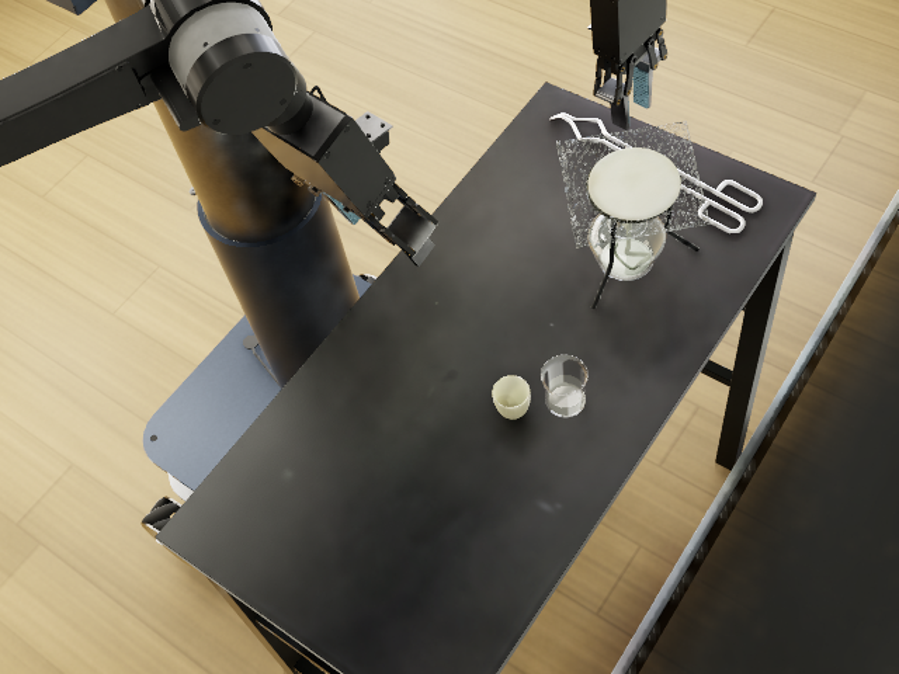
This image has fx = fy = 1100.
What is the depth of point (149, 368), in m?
2.262
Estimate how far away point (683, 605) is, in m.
1.868
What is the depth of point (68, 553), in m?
2.054
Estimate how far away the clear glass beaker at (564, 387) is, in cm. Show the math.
Real size ~ 7.4 cm
Opposite edges: (564, 353), (564, 418)
Size in the image = 418 - 353 = 65 px
Distance from the camera = focal length * real size / size in the image = 1100 * 7.4 / 65 = 125.2 cm
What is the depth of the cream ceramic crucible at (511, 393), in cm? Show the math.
Real size ~ 4.9 cm
Opposite edges: (511, 376), (511, 419)
Size in the image = 419 - 376 = 43 px
Distance from the camera = focal length * real size / size in the image = 1100 * 4.9 / 43 = 125.3 cm
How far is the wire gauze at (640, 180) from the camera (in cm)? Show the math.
Real size ~ 10.3 cm
Opposite edges: (590, 195), (678, 170)
Size in the image = sqrt((678 - 590)**2 + (195 - 170)**2) = 91 px
Distance from the camera = focal length * real size / size in the image = 1100 * 10.3 / 91 = 124.5 cm
